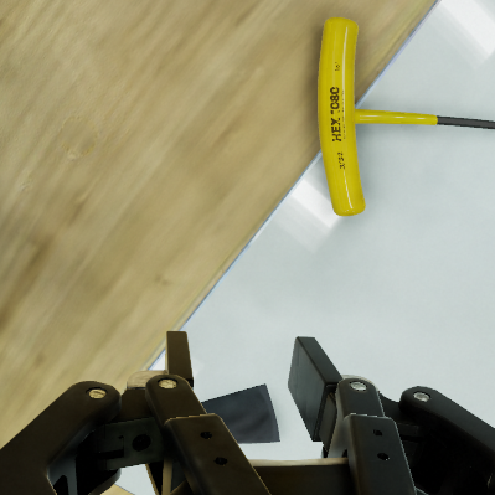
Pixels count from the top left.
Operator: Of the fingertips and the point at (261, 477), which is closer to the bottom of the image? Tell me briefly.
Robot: The point at (261, 477) is closer to the bottom edge than the fingertips.
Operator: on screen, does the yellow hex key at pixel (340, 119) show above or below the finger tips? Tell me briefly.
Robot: In the image, the yellow hex key at pixel (340, 119) is above the finger tips.
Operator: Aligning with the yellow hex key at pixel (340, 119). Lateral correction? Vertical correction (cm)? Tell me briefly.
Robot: Slide 4.1 cm to the right and 8.6 cm up.
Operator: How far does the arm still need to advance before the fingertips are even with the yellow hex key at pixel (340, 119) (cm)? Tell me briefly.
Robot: Approximately 2.4 cm.
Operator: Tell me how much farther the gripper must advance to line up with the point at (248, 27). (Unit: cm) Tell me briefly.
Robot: Around 4.2 cm forward.
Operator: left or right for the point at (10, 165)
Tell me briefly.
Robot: Left, no doubt.
